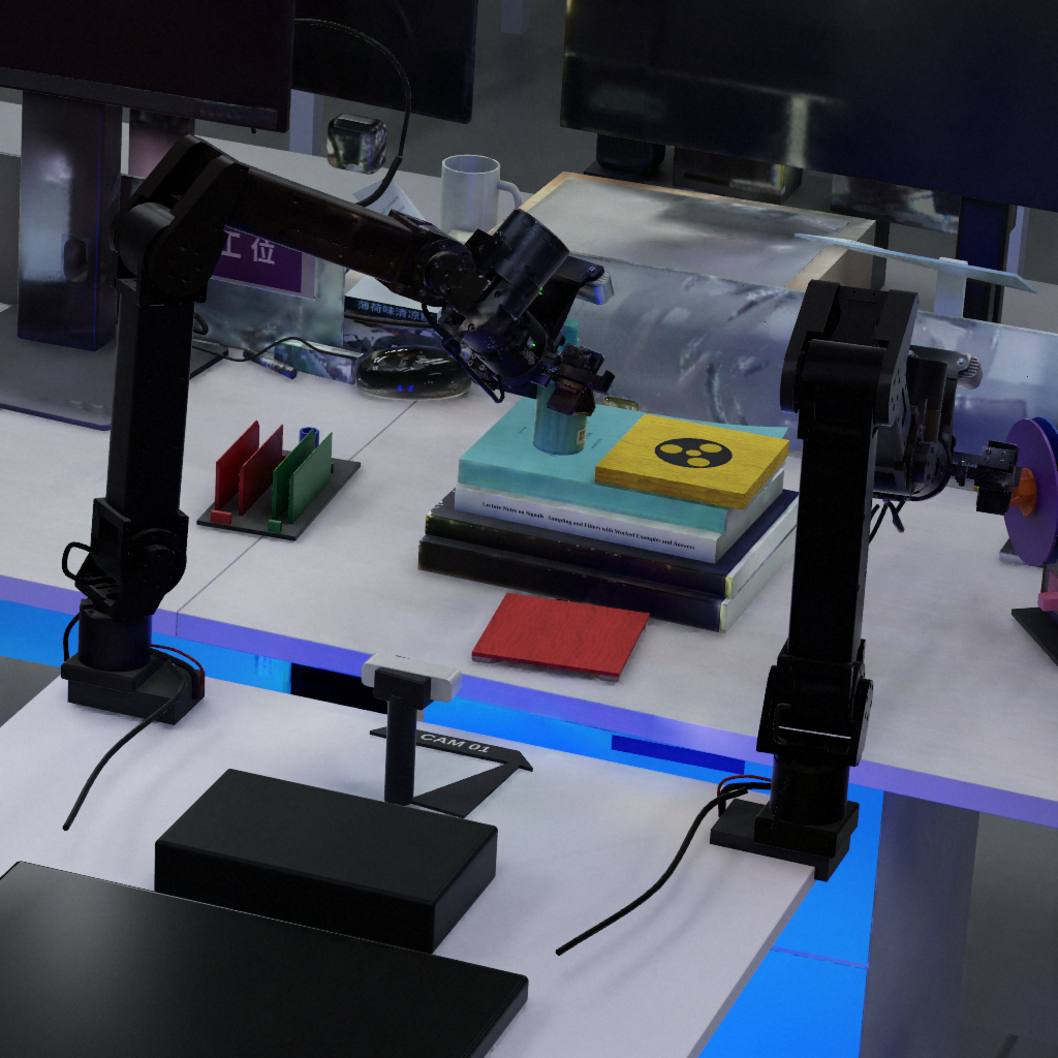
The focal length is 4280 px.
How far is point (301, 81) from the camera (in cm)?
449.0
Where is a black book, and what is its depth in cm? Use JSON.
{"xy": [469, 524], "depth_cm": 383.8}
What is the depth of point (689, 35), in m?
4.255
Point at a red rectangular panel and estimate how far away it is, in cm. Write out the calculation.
Pixel: (591, 644)
Endpoints: (486, 626), (633, 648)
Span in pixels = sqrt((633 - 486)**2 + (648 - 626)**2) = 149 px
True span ~ 13.1 cm
Depth = focal length * true span / span in pixels = 4280 * 13.1 / 149 = 376.3 cm
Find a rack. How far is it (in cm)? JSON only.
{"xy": [274, 478], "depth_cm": 391.0}
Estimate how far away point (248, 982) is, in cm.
312.1
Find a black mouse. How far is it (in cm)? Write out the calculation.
Pixel: (387, 378)
Endpoints: (413, 345), (413, 400)
Span in pixels = 400 - 345 = 55 px
True span ~ 5.6 cm
Depth = focal length * true span / span in pixels = 4280 * 5.6 / 55 = 435.8 cm
